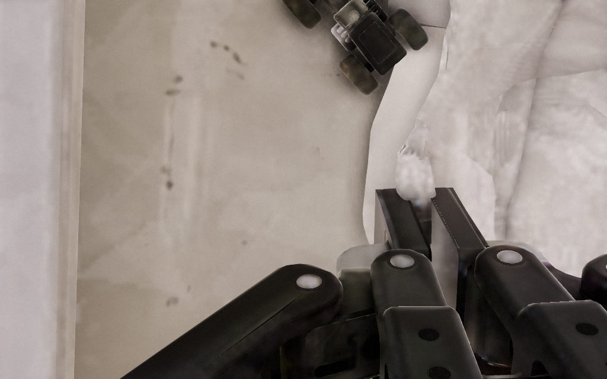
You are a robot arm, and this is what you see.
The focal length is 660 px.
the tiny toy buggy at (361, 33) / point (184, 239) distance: 8.9 cm
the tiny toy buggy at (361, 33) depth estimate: 18.7 cm
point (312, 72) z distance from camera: 20.2 cm
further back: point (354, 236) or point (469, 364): point (354, 236)
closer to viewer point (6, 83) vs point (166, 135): point (6, 83)
